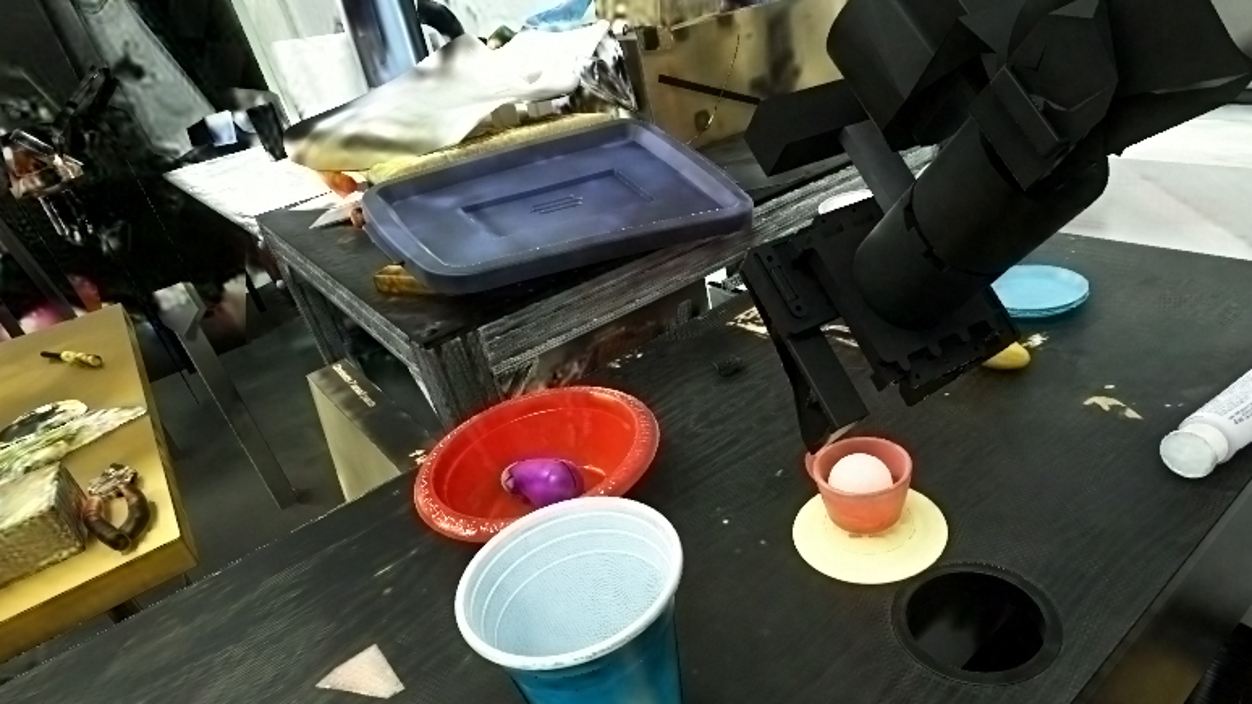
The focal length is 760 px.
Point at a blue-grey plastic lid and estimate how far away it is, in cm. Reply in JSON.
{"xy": [579, 211], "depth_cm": 80.4}
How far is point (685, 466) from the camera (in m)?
0.582
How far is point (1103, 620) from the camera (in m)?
0.402
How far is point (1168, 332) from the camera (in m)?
0.622
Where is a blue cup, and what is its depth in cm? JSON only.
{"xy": [566, 656], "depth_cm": 28.3}
